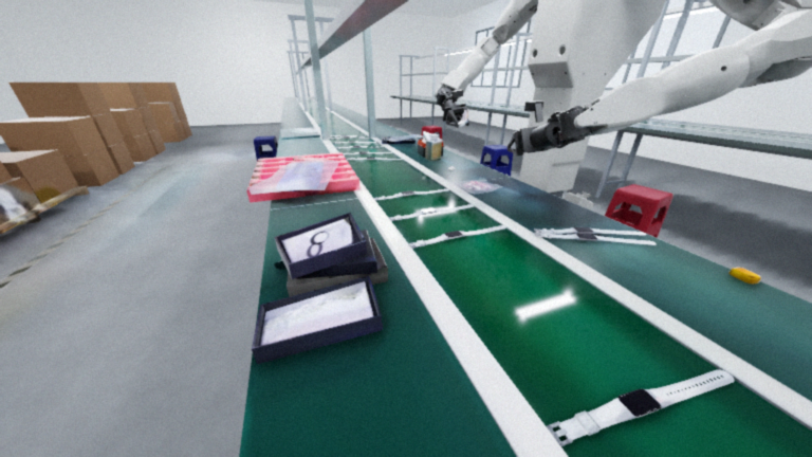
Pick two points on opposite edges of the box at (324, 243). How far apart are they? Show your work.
Actual size ≈ 14.8 cm
Endpoints: (281, 258), (361, 232)
Apparent size = √((361 - 281)² + (258 - 232)²) = 84 px
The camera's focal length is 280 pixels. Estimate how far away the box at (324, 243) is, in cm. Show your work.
Distance from the camera = focal length · actual size / apparent size = 280 · 14.8 / 84 = 49.3 cm
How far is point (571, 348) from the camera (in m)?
0.40
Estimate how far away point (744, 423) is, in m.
0.31
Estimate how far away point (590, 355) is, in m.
0.39
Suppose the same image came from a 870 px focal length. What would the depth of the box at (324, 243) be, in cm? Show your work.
Distance from the camera = focal length · actual size / apparent size = 870 · 14.8 / 84 = 153.3 cm
